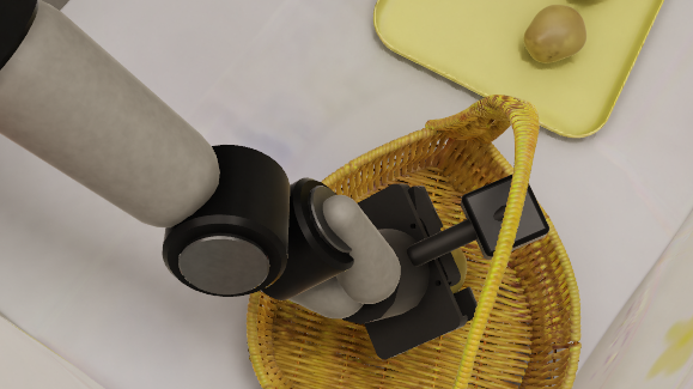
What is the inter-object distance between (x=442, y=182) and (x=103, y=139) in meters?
0.415

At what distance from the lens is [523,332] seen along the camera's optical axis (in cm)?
79.3

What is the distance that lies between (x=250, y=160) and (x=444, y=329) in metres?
0.195

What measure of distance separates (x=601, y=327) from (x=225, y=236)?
42.2cm

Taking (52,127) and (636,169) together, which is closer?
(52,127)

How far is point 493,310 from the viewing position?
789 mm

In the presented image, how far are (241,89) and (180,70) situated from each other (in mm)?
53

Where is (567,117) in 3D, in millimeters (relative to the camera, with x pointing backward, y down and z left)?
(-840, -64, -186)

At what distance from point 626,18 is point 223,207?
51.2cm

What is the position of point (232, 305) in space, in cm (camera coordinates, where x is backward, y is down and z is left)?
(-78.0, 8.8, 9.0)

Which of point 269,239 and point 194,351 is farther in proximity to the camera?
point 194,351

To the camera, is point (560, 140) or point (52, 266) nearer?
point (52, 266)

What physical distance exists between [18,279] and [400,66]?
1.168 feet

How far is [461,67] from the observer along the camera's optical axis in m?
0.842

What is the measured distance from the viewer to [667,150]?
84.5 cm

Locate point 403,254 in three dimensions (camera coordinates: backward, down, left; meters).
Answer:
(-0.615, 0.037, -0.035)

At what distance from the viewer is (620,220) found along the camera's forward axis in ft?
2.710

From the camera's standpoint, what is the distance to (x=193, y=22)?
2.734 feet

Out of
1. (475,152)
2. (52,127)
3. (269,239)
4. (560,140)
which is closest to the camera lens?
(52,127)

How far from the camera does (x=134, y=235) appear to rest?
786mm

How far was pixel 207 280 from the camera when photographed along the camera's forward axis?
0.509 metres

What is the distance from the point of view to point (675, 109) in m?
0.854

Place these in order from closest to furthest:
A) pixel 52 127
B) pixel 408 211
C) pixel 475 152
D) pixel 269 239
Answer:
pixel 52 127 < pixel 269 239 < pixel 408 211 < pixel 475 152
